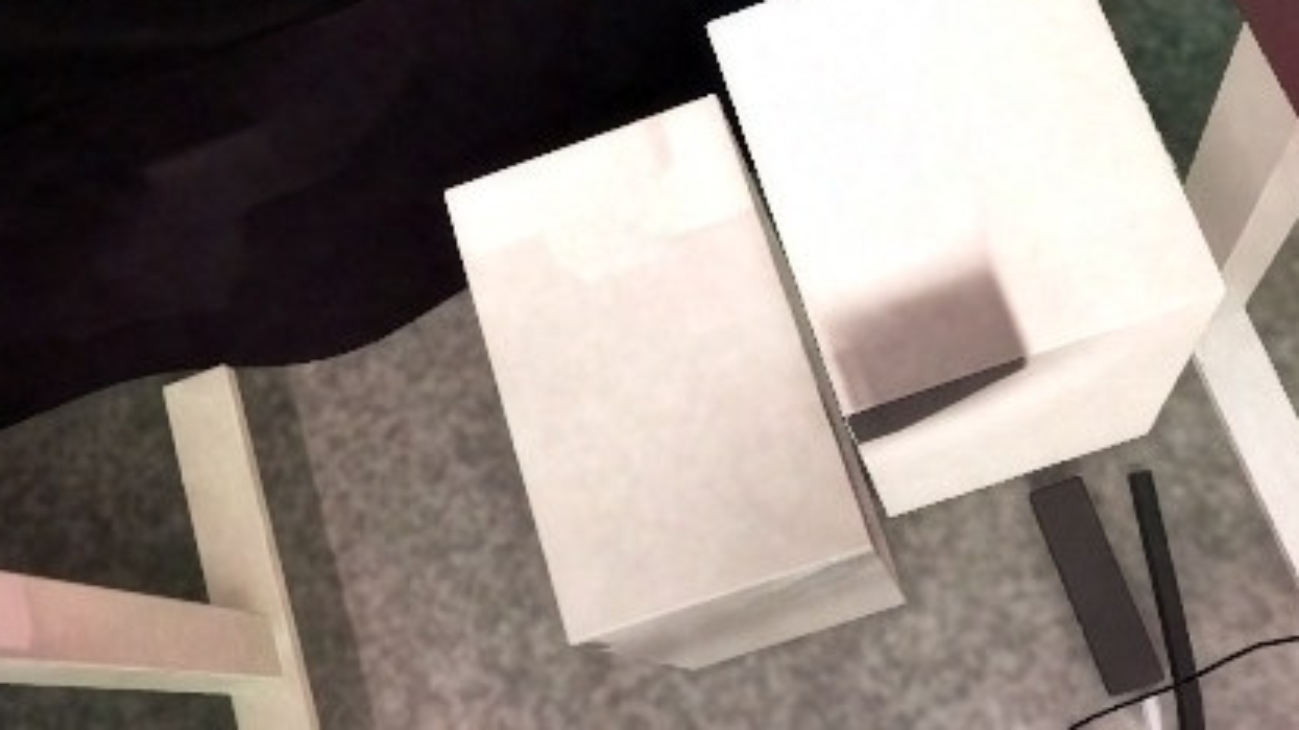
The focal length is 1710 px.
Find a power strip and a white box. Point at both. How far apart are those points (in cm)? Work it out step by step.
Power strip: pixel (1065, 527), depth ≈ 168.1 cm
White box: pixel (984, 277), depth ≈ 119.8 cm
Difference across the image ≈ 34.0 cm
Depth difference = 168.1 - 119.8 = 48.3 cm
Total distance = sqrt(difference across the image^2 + depth difference^2) = sqrt(34.0^2 + 48.3^2) = 59.1 cm
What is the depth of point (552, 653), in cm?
179.0
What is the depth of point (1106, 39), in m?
1.229
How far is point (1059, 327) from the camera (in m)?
1.176
